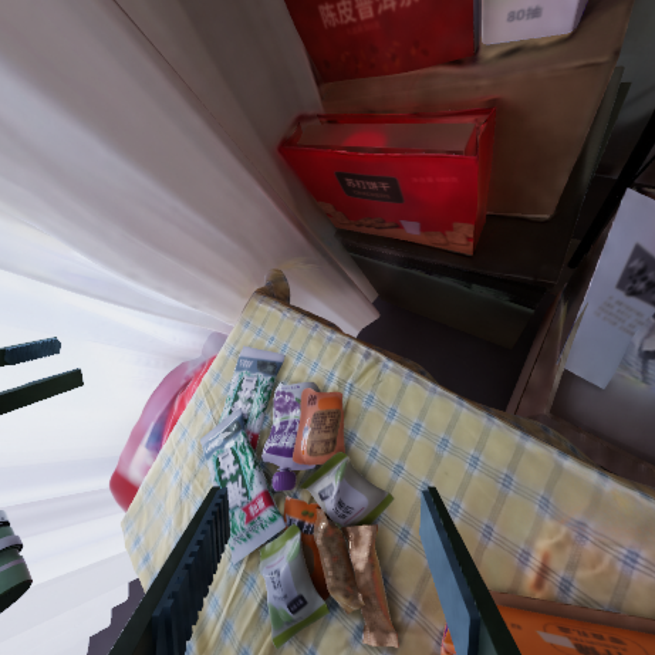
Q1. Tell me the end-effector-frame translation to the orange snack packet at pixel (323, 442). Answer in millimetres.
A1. Left: 9mm, down: 92mm and forward: 187mm.

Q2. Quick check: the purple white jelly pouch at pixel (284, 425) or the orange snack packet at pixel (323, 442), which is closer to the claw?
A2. The orange snack packet.

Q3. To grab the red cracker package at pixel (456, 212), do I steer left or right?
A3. Right.

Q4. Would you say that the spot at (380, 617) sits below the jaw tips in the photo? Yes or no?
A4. Yes.

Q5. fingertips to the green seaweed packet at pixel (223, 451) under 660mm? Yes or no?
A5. Yes.

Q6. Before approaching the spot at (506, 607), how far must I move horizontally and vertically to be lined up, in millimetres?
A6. Right: 145mm and down: 169mm.

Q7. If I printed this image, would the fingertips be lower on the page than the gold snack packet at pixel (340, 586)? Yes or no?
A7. No.

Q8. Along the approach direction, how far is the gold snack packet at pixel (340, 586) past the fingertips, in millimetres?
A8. 116mm.

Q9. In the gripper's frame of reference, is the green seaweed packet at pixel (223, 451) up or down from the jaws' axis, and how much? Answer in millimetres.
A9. Down: 134mm.

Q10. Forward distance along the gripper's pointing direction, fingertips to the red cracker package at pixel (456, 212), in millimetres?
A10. 343mm.

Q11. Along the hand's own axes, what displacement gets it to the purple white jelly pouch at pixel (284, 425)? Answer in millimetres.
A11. Left: 58mm, down: 92mm and forward: 221mm.

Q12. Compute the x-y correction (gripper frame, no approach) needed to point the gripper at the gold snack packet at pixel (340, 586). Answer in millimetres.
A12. Right: 10mm and down: 188mm.

